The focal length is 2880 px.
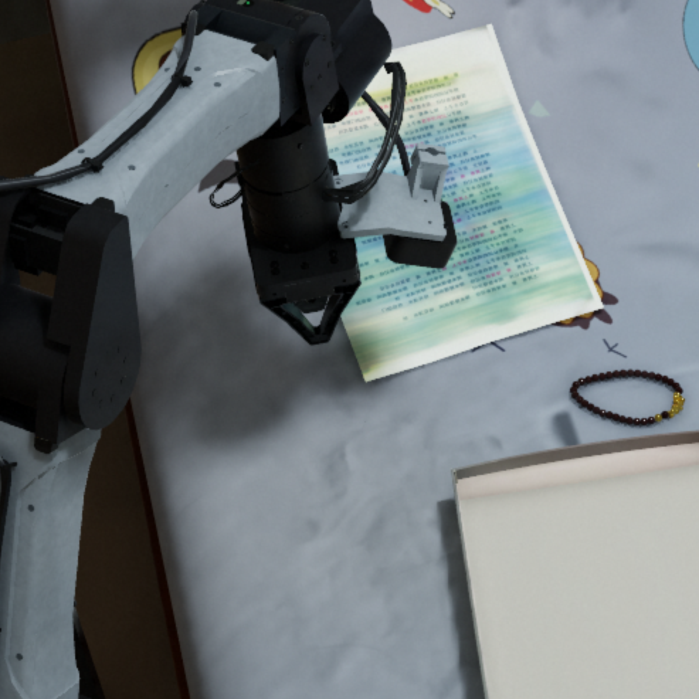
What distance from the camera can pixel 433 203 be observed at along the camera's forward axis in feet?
6.106

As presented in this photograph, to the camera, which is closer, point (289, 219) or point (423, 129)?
point (289, 219)

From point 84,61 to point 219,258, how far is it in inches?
9.74

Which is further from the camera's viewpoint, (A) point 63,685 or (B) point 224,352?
(B) point 224,352

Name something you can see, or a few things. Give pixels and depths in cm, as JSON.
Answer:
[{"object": "shallow open box", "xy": [652, 594], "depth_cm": 184.5}, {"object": "dark red bead bracelet", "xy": [678, 400], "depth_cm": 195.5}]

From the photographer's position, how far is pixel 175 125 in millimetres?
1635

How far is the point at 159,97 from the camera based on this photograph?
5.390ft

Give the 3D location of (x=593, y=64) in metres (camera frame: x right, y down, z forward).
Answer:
(0.183, -0.214, 2.162)

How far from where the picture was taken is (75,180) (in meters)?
1.594

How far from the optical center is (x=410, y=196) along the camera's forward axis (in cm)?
185.9

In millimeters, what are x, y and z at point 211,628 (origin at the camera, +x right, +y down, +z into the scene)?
(-91, 186, 1922)

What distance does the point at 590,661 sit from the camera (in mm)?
1817

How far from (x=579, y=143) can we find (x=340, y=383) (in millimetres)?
267

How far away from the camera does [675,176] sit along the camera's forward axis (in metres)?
2.091

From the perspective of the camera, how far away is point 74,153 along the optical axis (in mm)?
1617

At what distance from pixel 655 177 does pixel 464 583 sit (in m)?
0.379

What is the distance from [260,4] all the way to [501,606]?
1.381ft

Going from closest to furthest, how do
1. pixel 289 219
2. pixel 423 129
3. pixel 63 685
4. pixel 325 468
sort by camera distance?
1. pixel 63 685
2. pixel 289 219
3. pixel 325 468
4. pixel 423 129
